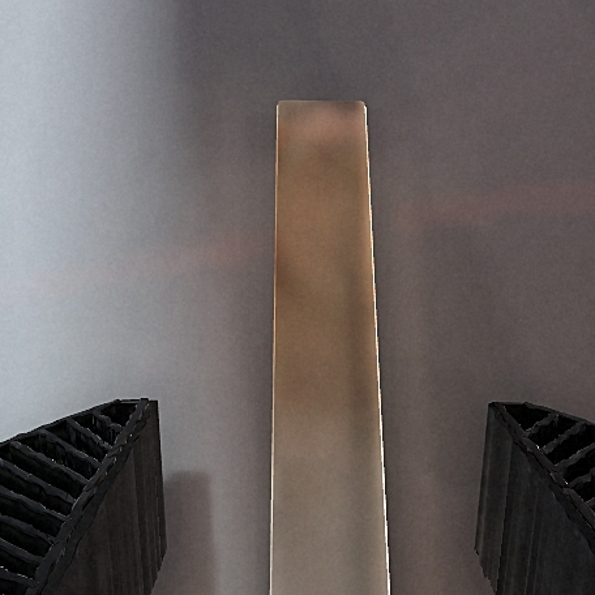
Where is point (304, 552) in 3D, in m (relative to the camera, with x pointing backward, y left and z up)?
(-0.106, -0.001, -0.038)

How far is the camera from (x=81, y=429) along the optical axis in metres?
0.10

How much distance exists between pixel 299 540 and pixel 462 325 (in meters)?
0.06

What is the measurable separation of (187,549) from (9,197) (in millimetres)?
84

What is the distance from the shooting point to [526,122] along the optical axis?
0.540ft

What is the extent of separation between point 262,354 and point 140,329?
0.080 ft

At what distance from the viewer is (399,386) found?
5.36 inches

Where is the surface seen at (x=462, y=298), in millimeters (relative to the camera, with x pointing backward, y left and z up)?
(-145, -33, 0)

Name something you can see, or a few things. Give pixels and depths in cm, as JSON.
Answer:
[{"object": "wooden batten", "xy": [338, 369], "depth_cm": 11.9}]

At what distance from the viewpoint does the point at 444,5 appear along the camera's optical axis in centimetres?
18.1

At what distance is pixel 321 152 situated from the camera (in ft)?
0.46

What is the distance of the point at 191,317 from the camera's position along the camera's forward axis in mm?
143

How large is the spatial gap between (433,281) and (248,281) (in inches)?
1.46

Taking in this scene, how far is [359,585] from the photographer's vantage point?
0.341ft

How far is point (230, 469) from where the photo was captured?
0.13 metres
